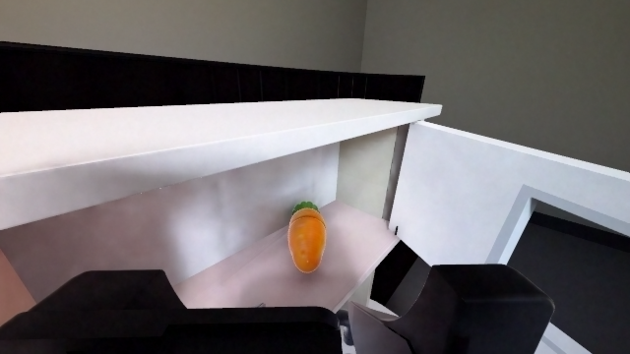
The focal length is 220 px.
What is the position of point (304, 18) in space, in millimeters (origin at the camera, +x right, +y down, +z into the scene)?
(-78, -1202, 1666)

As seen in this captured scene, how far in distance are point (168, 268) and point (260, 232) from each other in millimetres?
82

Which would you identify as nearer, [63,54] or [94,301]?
[94,301]

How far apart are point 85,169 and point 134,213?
11.9 cm

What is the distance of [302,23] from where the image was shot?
65.55 inches

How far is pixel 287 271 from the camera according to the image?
19.3 cm

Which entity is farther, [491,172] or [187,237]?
[187,237]

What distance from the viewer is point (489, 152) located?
0.145 metres

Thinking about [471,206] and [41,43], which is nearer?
[471,206]

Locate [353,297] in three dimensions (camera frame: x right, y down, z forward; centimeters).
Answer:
(6.1, 19.0, 34.7)

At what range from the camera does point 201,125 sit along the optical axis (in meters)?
0.091

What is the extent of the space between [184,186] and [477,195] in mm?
210

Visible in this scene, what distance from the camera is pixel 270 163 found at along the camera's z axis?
0.696 ft

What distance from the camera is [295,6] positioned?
158.2 centimetres

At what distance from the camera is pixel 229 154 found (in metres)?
0.072

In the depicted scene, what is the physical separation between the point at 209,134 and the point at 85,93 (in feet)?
2.711

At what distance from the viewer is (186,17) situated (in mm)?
1136

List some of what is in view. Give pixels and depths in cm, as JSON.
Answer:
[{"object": "orange toy carrot", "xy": [307, 230], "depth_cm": 19.1}]
